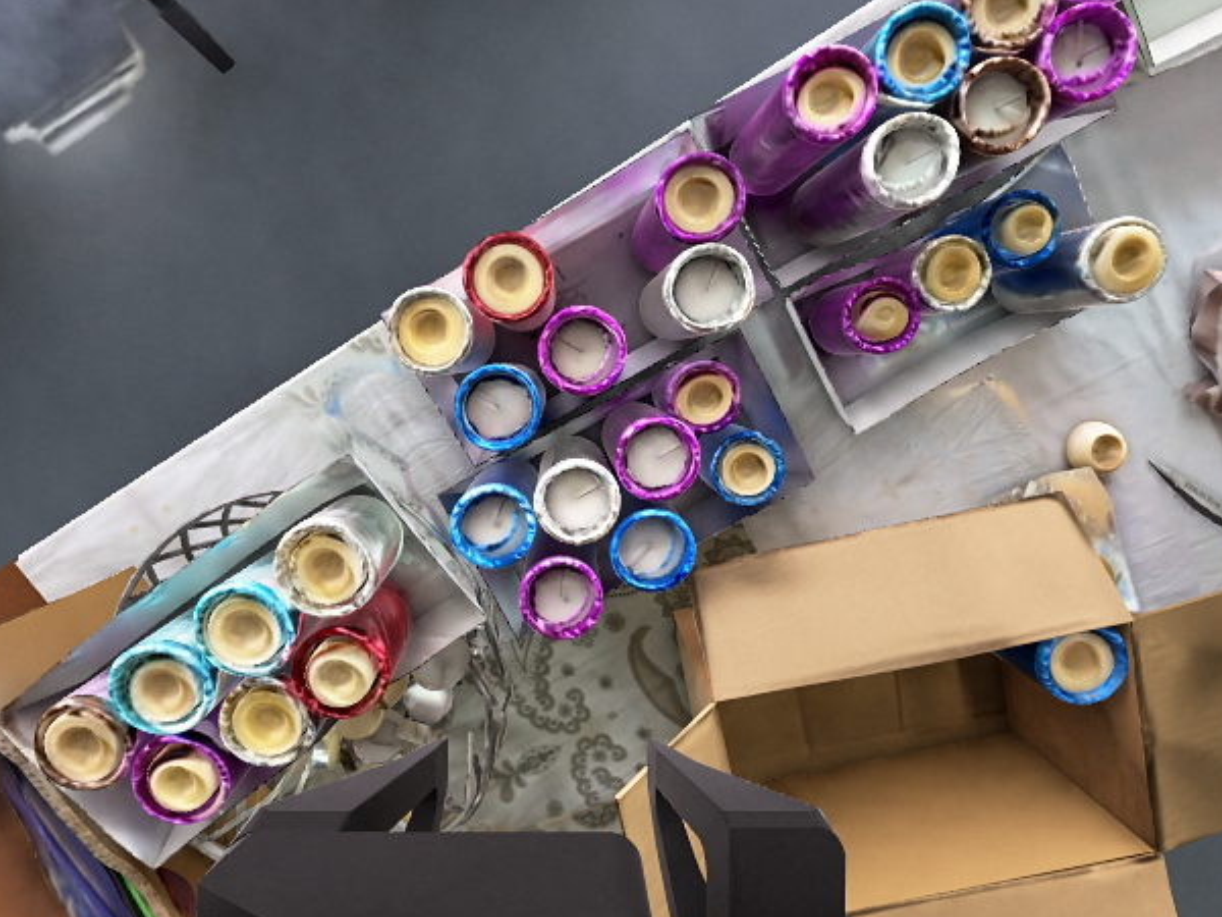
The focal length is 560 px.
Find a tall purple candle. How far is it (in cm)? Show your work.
Location: (797, 141)
Edges: (774, 91), (832, 150)
Span in pixels = √((832 - 774)² + (150 - 91)²) = 83 px
Actual span ≈ 4.8 cm
Distance = focal length × actual span / span in pixels = 560 × 4.8 / 83 = 32.4 cm
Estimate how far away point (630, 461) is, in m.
0.335
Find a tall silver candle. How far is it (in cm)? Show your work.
Location: (907, 159)
Edges: (790, 221), (957, 138)
Span in pixels = √((957 - 790)² + (221 - 138)²) = 186 px
Actual span ≈ 11.3 cm
Distance = focal length × actual span / span in pixels = 560 × 11.3 / 186 = 34.0 cm
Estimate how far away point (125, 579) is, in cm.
43.7
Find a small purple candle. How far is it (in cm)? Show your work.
Location: (858, 312)
Edges: (865, 281), (865, 354)
Span in pixels = 354 - 281 = 73 px
Actual span ≈ 4.8 cm
Distance = focal length × actual span / span in pixels = 560 × 4.8 / 73 = 36.8 cm
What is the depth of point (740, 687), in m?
0.331
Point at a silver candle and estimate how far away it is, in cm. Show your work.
Location: (726, 282)
Edges: (686, 248), (704, 336)
Span in pixels = √((704 - 686)² + (336 - 248)²) = 90 px
Actual span ≈ 5.0 cm
Distance = focal length × actual span / span in pixels = 560 × 5.0 / 90 = 31.1 cm
